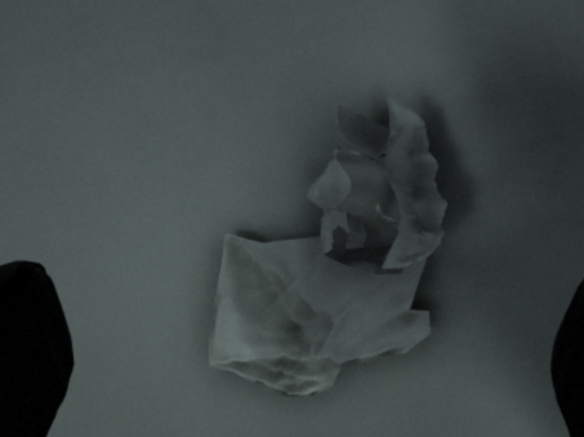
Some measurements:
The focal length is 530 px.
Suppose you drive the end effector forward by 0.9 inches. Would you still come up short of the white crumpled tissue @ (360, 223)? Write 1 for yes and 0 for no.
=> 1
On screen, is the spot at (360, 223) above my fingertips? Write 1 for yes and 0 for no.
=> 1
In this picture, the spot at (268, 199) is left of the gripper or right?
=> left
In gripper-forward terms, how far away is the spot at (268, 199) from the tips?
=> 3.8 inches
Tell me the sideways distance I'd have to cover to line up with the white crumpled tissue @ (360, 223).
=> right by 0.4 inches
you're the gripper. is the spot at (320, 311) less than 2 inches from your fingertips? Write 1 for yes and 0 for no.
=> 0
